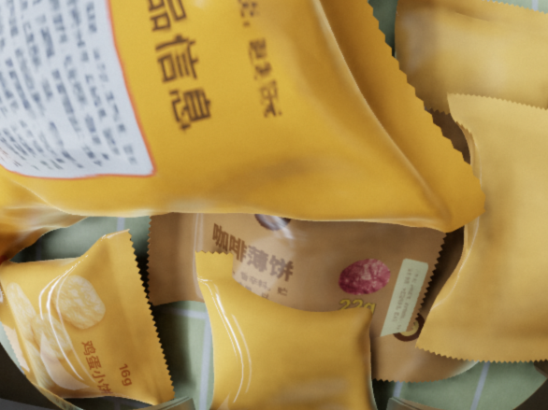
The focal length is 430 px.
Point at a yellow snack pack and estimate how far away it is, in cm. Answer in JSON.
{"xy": [83, 346], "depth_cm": 13.6}
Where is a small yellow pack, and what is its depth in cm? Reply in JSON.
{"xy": [264, 378], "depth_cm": 13.6}
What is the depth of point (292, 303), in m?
0.139
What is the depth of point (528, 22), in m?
0.143
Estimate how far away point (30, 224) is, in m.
0.126
